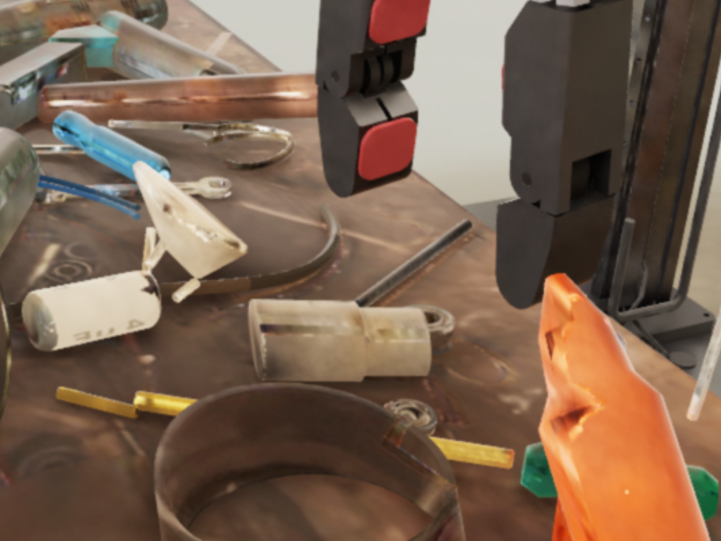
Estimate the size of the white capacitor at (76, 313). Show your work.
Real span ≈ 6.4 cm
Edge pixels: (24, 324), (160, 297)
Apparent span = sqrt((160 - 24)^2 + (324 - 297)^2) = 139 px
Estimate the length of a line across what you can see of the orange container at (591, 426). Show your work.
Real span ≈ 4.7 cm
Edge pixels: (556, 486), (679, 445)
Apparent span = sqrt((679 - 556)^2 + (486 - 445)^2) = 130 px
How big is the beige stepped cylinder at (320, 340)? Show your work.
Real span ≈ 8.3 cm
Edge pixels: (250, 339), (429, 343)
Apparent span = sqrt((429 - 250)^2 + (343 - 339)^2) = 179 px
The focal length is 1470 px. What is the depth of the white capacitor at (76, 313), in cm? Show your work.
Distance = focal length * real span / apparent span = 1470 * 6.4 / 139 = 67.7 cm
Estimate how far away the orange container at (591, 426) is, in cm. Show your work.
Distance = focal length * real span / apparent span = 1470 * 4.7 / 130 = 53.1 cm
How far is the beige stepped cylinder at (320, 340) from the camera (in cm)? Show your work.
Distance = focal length * real span / apparent span = 1470 * 8.3 / 179 = 68.2 cm
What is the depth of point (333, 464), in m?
0.619
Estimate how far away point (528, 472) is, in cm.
61.2
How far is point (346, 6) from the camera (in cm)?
68.7
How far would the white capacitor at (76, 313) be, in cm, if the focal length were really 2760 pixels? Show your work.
Distance = focal length * real span / apparent span = 2760 * 6.4 / 139 = 127.1 cm
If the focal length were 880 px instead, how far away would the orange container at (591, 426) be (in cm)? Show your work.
Distance = focal length * real span / apparent span = 880 * 4.7 / 130 = 31.8 cm
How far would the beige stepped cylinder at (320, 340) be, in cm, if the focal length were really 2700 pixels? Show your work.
Distance = focal length * real span / apparent span = 2700 * 8.3 / 179 = 125.2 cm
